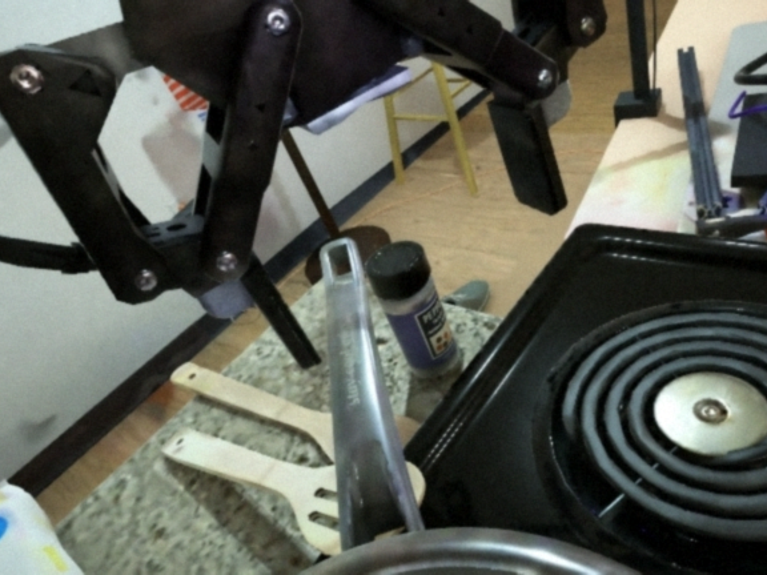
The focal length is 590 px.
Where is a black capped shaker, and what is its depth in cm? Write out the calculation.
Position in the image: (422, 309)
Opposite edges: (398, 340), (447, 320)
Apparent size = sqrt((447 - 398)^2 + (340 - 320)^2) = 53 px
Real size: about 4.0 cm
Distance = focal length * real size / apparent size = 590 * 4.0 / 53 = 44.5 cm
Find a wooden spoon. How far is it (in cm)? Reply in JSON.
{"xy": [278, 409], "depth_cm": 49.1}
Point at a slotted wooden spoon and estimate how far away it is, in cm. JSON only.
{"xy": [266, 477], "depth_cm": 38.4}
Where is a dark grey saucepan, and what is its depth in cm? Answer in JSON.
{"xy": [362, 467], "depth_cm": 21.3}
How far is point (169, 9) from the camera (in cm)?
12.5
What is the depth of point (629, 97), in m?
0.940
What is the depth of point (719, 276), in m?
0.384
